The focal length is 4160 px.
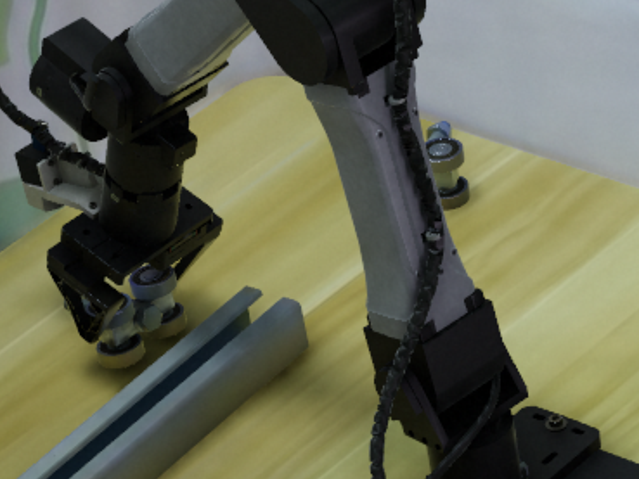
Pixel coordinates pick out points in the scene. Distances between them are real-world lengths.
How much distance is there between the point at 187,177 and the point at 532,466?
0.535 metres

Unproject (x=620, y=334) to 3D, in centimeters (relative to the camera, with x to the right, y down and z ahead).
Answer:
(22.1, 7.0, 305.1)

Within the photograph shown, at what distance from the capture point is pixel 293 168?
331.2 cm

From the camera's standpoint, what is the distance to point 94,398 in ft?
10.105

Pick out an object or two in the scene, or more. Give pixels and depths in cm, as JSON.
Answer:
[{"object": "metal rail", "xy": [232, 370], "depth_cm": 302.4}]

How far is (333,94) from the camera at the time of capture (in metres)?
2.726

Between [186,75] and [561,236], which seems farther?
[561,236]

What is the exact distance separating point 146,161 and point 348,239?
0.936 feet

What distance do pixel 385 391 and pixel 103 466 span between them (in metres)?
0.258

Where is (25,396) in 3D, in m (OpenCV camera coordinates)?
(-0.219, 0.117, 3.095)

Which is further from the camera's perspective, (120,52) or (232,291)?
(232,291)

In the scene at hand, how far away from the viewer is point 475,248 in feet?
10.422

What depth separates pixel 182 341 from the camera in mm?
3051

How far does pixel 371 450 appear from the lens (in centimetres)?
277.3

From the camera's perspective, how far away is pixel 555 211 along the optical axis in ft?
10.510

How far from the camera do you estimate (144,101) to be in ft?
9.547

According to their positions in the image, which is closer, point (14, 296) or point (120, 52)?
point (120, 52)

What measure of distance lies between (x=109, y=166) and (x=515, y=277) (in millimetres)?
337
